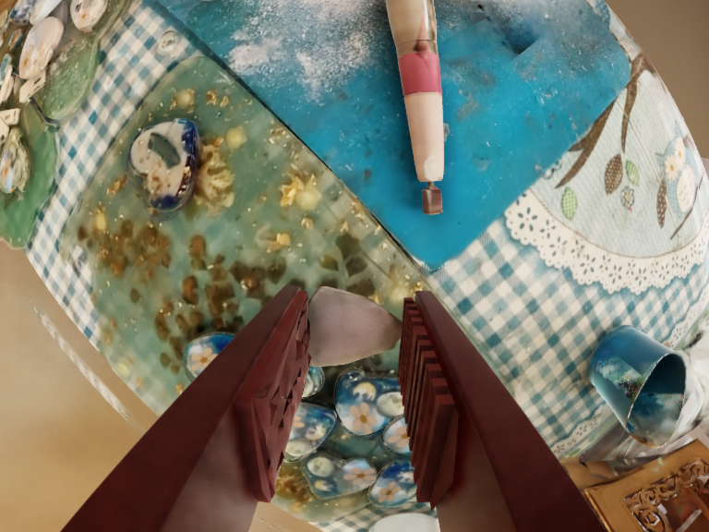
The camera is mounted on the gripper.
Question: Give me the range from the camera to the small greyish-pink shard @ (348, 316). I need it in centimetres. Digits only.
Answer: 7.6

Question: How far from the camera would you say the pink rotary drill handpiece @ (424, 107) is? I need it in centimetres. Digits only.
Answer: 13.8

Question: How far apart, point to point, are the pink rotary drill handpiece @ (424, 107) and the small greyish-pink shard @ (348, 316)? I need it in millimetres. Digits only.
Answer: 109

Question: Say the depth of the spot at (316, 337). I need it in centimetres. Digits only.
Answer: 7.8

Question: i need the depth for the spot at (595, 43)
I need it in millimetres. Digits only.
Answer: 138

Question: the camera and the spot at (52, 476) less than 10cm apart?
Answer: no

